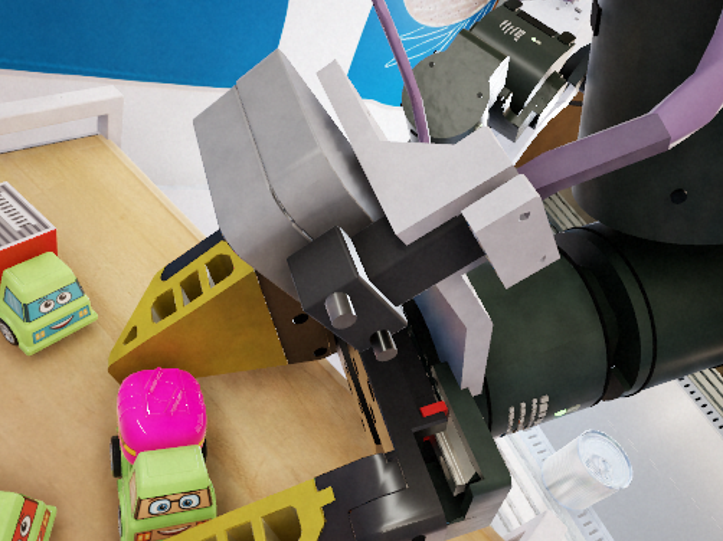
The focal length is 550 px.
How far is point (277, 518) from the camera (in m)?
0.14
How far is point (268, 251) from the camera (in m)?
0.10
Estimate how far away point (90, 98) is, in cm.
26.7
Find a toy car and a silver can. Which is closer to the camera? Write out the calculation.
Toy car: at (157, 406), depth ≈ 16.8 cm
Silver can: at (568, 484), depth ≈ 65.9 cm
Compare the depths: 16.8 < 65.9
Closer: toy car
